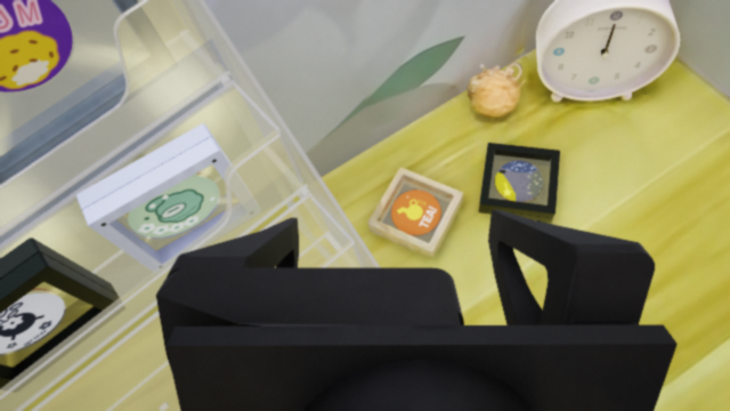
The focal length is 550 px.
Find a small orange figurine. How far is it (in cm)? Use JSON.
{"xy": [495, 91], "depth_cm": 53.1}
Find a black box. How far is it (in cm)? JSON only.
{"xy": [510, 179], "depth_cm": 51.6}
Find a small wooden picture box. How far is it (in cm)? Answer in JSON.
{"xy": [423, 217], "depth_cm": 51.0}
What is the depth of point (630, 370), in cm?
11.3
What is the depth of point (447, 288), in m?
0.127
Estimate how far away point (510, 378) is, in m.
0.114
